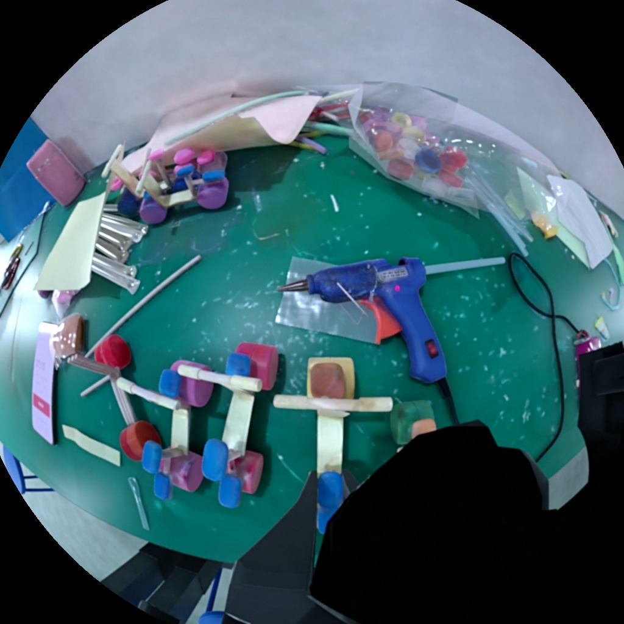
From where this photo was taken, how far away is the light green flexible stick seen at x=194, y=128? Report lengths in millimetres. 239 millimetres
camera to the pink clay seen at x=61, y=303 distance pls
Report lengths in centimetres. 18.1 centimetres
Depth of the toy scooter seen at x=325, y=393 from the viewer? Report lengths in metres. 0.121 metres
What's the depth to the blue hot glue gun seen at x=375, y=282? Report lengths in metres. 0.176 metres
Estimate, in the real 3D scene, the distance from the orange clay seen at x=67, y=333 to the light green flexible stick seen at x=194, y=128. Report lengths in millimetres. 316 millimetres
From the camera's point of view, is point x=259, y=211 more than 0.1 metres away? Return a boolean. true
